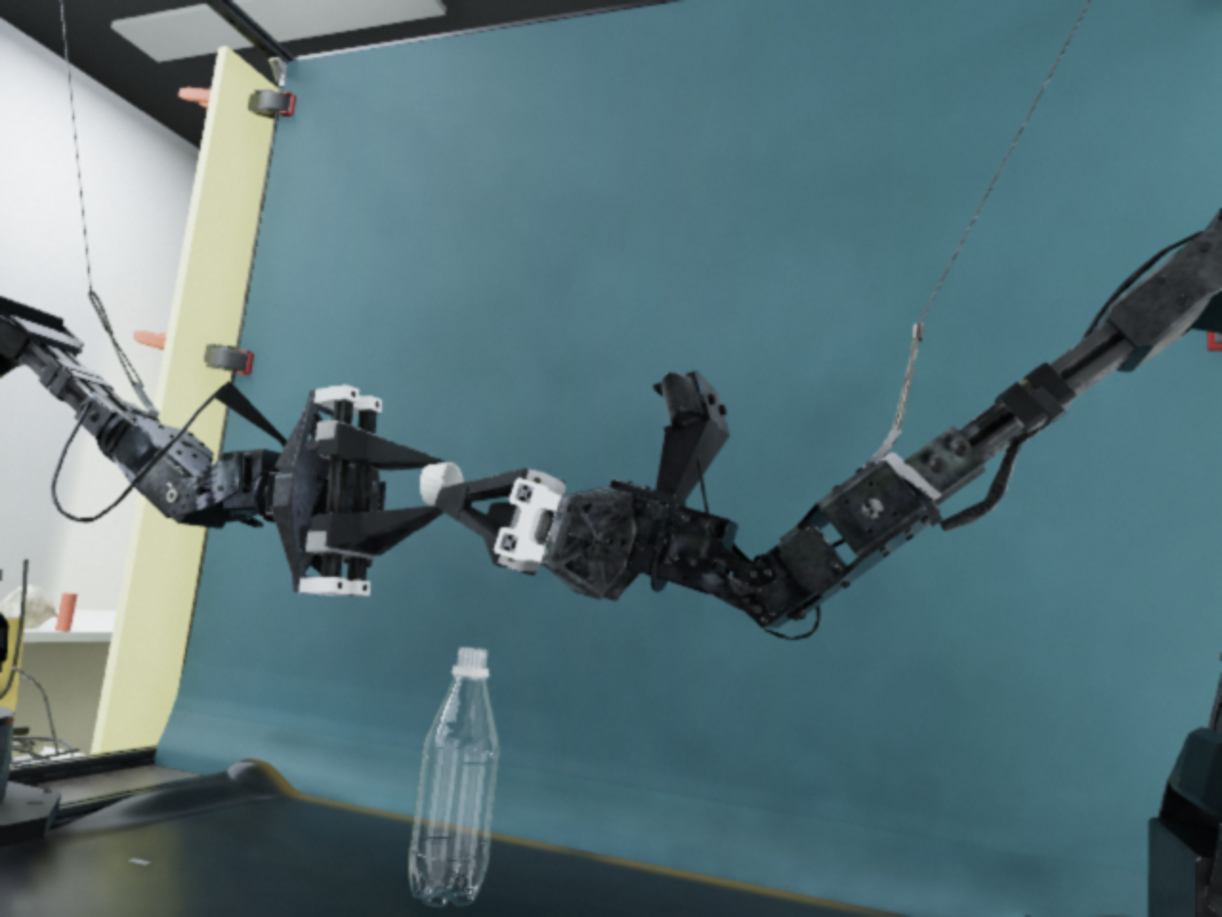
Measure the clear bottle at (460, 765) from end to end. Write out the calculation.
Actual size ~ 20.4 cm
Opposite edges: (442, 907), (476, 648)
Size in pixels = sqrt((476 - 442)**2 + (907 - 648)**2) = 261 px
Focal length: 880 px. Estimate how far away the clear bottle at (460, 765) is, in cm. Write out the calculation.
Distance from the camera = focal length * actual size / size in pixels = 880 * 20.4 / 261 = 68.8 cm
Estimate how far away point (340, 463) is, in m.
0.638
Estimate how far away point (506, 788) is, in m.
0.973
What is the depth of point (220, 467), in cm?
66.6
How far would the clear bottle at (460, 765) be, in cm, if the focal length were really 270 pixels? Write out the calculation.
Distance from the camera = focal length * actual size / size in pixels = 270 * 20.4 / 261 = 21.1 cm
